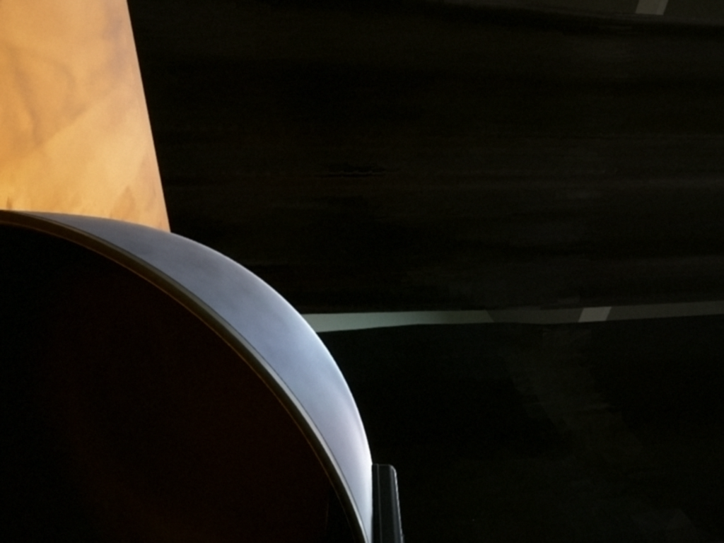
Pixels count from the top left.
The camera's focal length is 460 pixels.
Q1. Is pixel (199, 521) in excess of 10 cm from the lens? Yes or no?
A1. Yes

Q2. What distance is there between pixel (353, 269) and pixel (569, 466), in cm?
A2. My estimate is 40.3 cm.

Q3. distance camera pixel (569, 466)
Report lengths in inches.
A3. Its depth is about 24.4 in.

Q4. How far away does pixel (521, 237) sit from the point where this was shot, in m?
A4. Maybe 0.740 m.

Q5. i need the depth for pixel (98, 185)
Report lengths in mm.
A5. Roughly 352 mm.

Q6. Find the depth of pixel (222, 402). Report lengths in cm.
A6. Roughly 17.5 cm from the viewpoint.

